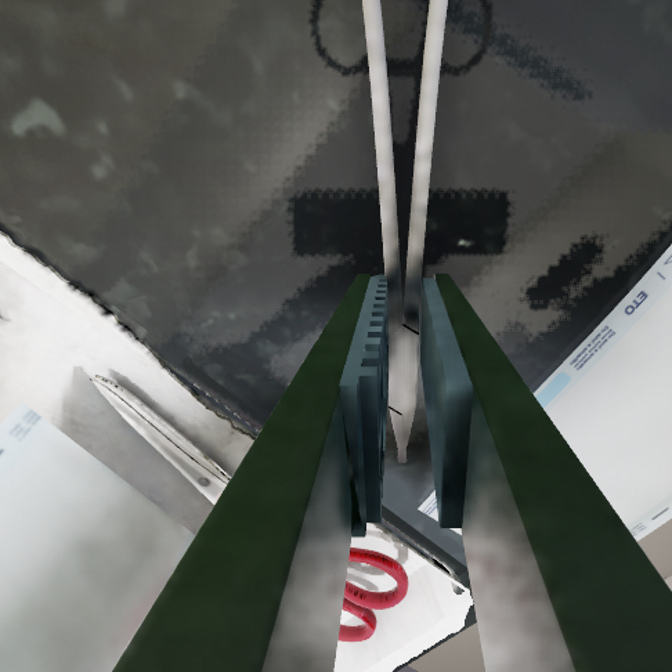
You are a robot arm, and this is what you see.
Measured in 3D, the distance from the red-handled scissors located at (134, 411) to the point at (150, 481) is 2.0 in.
The point at (148, 564) lies at a distance from the point at (65, 602) of about 1.0 in.
The real-world distance between the point at (97, 546) and the point at (253, 537) is approximately 6.9 in.
Looking through the camera, the red-handled scissors located at (134, 411) is about 7.1 in away.
For the point at (97, 546) versus the point at (150, 481), the deeper object is the point at (150, 481).
Looking through the camera, the point at (390, 633) is about 8.4 in away.
